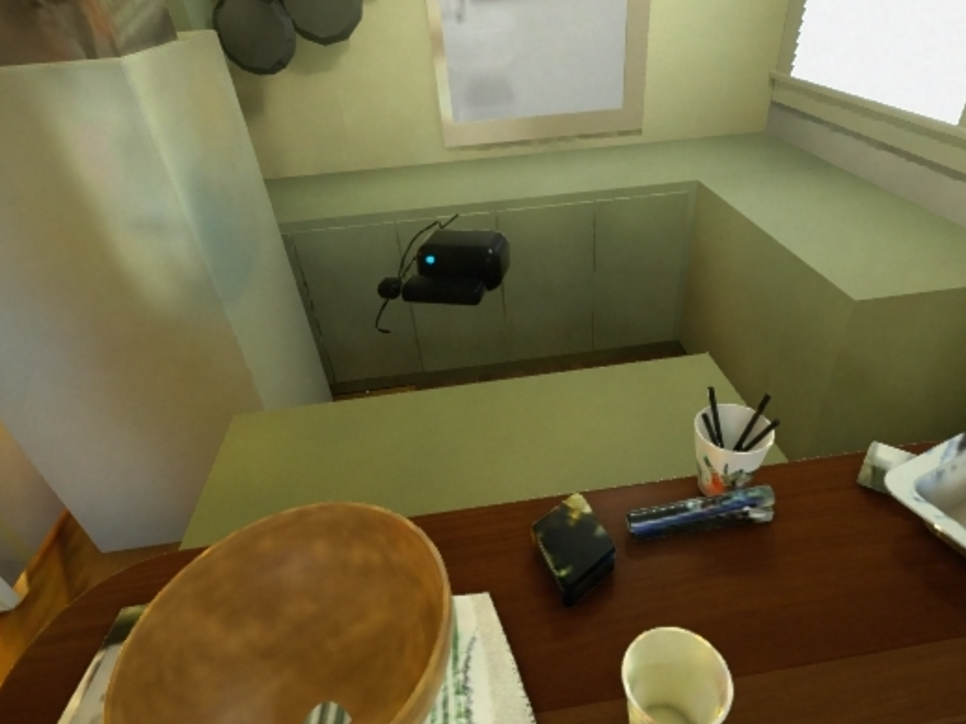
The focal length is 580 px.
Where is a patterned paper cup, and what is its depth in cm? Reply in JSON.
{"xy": [656, 674], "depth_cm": 53.0}
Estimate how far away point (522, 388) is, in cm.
123.1
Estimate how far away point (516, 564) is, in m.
0.693
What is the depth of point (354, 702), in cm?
55.5
